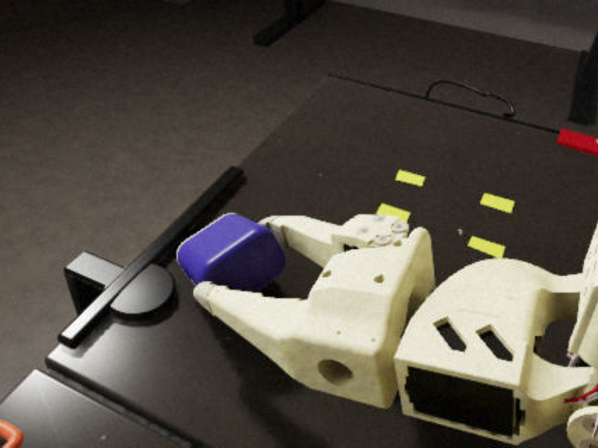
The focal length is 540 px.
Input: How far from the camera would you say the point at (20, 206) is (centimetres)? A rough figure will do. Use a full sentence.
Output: The camera sees the point at (20, 206) at a depth of 144 cm.
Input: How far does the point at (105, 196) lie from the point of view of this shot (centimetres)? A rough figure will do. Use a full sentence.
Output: The point at (105, 196) lies at roughly 150 cm from the camera.
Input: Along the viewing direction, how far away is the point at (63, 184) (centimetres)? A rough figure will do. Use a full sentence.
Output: The estimated depth of the point at (63, 184) from the camera is 153 cm.
